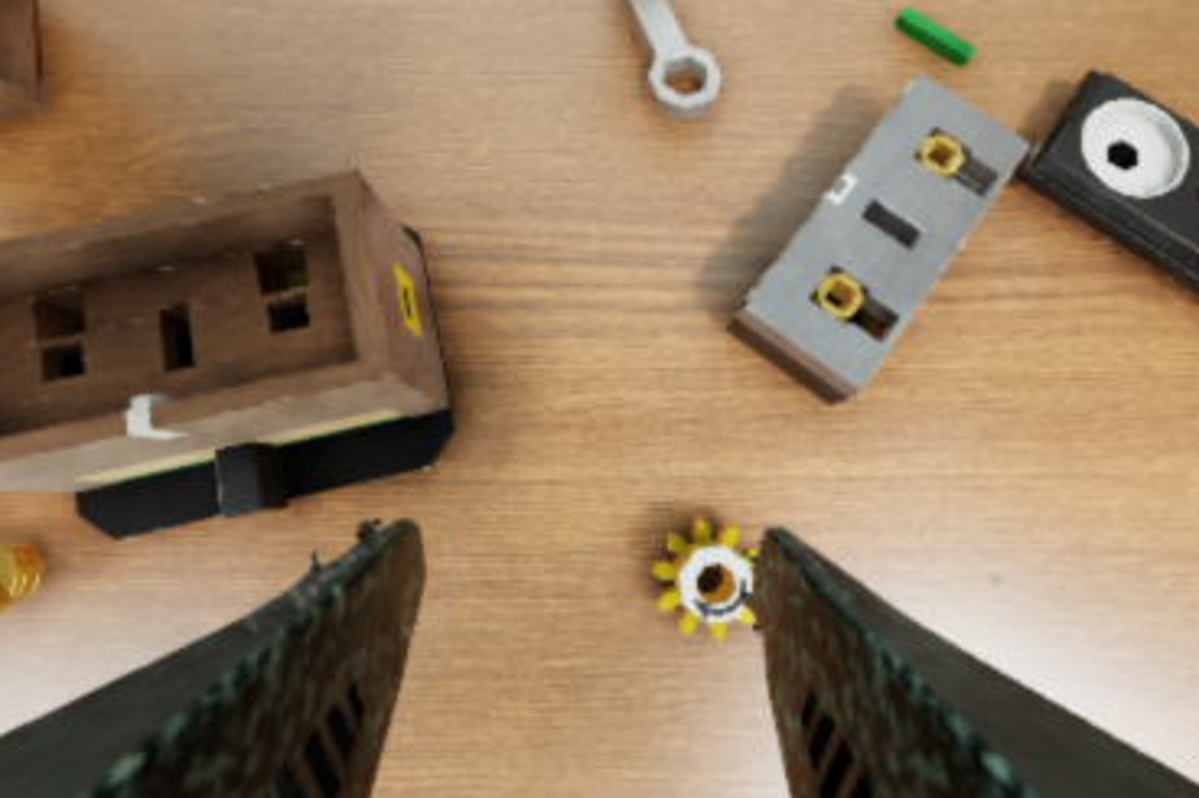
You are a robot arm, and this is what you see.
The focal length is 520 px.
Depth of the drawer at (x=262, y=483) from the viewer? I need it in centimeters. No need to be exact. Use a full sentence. The drawer at (x=262, y=483) is at a depth of 17 cm.
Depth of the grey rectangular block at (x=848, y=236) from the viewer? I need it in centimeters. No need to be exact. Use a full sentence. The grey rectangular block at (x=848, y=236) is at a depth of 18 cm.
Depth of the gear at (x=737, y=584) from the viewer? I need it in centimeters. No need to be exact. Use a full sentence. The gear at (x=737, y=584) is at a depth of 17 cm.
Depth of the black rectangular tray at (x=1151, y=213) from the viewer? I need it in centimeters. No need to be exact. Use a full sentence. The black rectangular tray at (x=1151, y=213) is at a depth of 20 cm.
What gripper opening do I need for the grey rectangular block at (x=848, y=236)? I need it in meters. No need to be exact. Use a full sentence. From the image, the width of the grey rectangular block at (x=848, y=236) is estimated at 0.05 m.
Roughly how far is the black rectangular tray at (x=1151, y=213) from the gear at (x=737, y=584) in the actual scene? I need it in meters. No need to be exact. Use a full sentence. Taking depth into account, the black rectangular tray at (x=1151, y=213) and the gear at (x=737, y=584) are 0.21 m apart.
